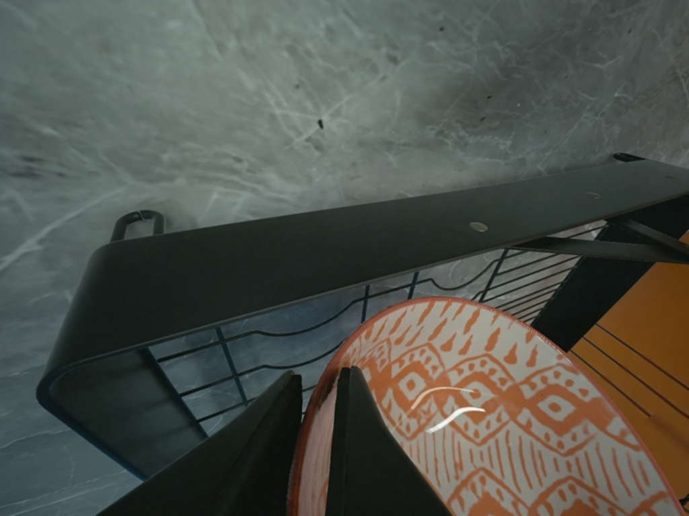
Q: Depth of the black dish rack at (93,367) from the viewer? In millimeters, please. Answer in JSON.
A: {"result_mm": 87}
Q: Depth of the point at (597,317) from the viewer? In millimeters, please. Answer in JSON.
A: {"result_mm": 307}
Q: Depth of the point at (411,332) from the viewer? In millimeters, please. Answer in JSON.
A: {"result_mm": 111}
Q: Depth of the point at (511,204) from the viewer? In millimeters, please. Answer in JSON.
A: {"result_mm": 146}
Q: Depth of the point at (73,131) from the viewer? In millimeters, please. Answer in JSON.
A: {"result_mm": 97}
Q: Depth of the point at (438,390) from the viewer? In millimeters, please. Answer in JSON.
A: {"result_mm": 126}
Q: I'd like to know the distance between the point at (73,131) and the point at (511,204). In millimeters, please. Answer in JSON.
A: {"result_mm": 191}
Q: Say the depth of the point at (480,457). In millimeters, please. Answer in JSON.
A: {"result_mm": 117}
